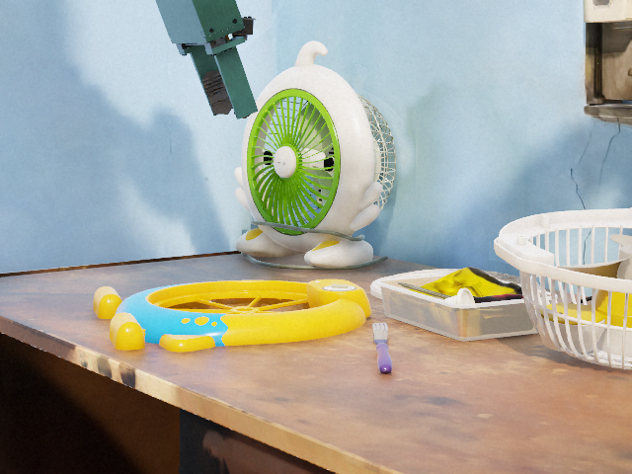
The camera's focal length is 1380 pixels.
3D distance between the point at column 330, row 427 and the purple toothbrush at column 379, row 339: 0.28 metres
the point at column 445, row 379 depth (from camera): 1.12 metres
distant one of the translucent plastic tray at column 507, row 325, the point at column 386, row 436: the translucent plastic tray at column 507, row 325
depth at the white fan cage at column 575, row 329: 1.16 metres
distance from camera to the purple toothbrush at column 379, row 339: 1.26 metres
